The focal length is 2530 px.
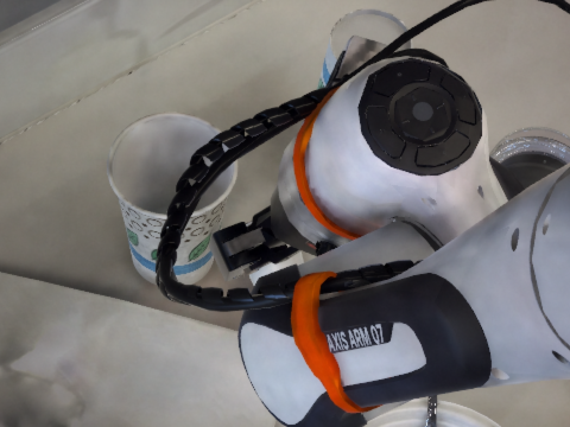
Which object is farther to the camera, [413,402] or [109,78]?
[109,78]

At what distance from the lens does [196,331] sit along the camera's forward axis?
177.6cm

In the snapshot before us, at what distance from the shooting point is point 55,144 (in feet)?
6.19

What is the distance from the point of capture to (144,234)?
1757 millimetres

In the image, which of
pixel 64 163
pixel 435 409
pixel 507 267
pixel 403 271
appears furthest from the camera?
pixel 64 163

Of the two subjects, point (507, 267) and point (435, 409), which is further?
point (435, 409)

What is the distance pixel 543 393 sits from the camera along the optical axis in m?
1.78

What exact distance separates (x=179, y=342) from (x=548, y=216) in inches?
25.15

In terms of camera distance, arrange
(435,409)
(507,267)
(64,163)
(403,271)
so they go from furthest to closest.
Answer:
(64,163) → (435,409) → (403,271) → (507,267)

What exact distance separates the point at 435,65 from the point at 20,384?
50.2cm

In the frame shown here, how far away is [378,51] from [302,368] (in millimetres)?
260

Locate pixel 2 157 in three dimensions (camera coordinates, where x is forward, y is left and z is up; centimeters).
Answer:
(187.9, 20.9, 4.2)

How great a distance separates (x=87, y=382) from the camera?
1769mm

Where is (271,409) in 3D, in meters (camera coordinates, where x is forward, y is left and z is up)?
(1.417, 0.008, -0.110)

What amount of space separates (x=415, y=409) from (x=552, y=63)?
1.188 ft

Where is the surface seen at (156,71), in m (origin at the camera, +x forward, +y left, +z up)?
(1.927, 0.098, 0.108)

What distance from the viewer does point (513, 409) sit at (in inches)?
69.86

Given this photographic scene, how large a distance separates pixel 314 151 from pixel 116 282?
41.2cm

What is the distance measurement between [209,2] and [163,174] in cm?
18.2

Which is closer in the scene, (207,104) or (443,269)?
(443,269)

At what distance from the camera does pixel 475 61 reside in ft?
6.38

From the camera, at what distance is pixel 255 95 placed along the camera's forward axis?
1918 millimetres

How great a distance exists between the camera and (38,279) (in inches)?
71.69
